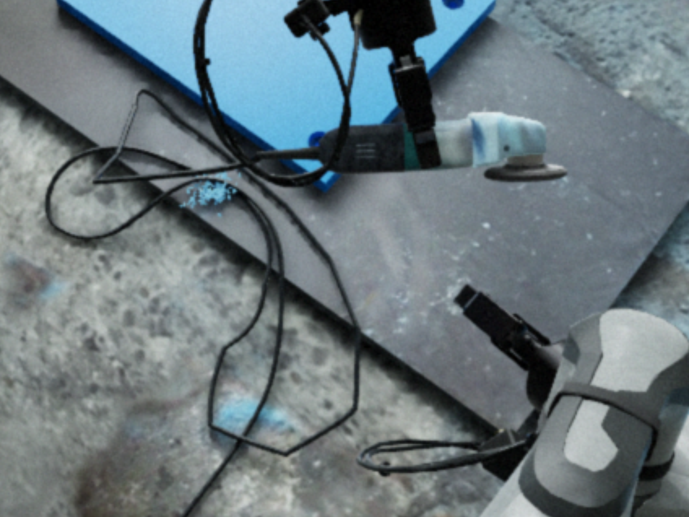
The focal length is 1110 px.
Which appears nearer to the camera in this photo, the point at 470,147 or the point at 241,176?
the point at 470,147

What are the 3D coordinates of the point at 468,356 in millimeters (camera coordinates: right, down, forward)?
(144, 114, 1276)

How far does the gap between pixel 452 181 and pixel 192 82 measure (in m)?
0.352

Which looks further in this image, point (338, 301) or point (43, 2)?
point (43, 2)

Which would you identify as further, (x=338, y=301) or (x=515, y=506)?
(x=338, y=301)

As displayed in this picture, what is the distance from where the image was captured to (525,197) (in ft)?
4.489

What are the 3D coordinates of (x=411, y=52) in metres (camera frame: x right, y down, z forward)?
(0.064, -0.194, 1.044)

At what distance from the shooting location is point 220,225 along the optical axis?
53.06 inches

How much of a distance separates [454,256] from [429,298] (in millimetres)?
64

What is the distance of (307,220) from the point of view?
53.21 inches

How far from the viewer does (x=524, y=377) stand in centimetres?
126.6

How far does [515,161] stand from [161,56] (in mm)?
549

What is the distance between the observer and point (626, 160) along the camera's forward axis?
4.571ft

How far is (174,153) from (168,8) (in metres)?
0.207

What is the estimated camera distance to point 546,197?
4.490 feet

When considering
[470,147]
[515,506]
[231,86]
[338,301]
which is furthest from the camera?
[231,86]

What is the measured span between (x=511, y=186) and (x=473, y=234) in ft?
0.278

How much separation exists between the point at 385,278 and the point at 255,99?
0.940 ft

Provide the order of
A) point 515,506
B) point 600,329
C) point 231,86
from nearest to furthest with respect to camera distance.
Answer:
point 515,506 < point 600,329 < point 231,86

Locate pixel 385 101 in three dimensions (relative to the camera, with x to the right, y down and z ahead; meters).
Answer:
(0.052, -0.198, 1.398)

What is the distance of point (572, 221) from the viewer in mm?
1354

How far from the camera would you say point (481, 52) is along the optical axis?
1.462 metres

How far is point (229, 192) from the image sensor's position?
1.367 m
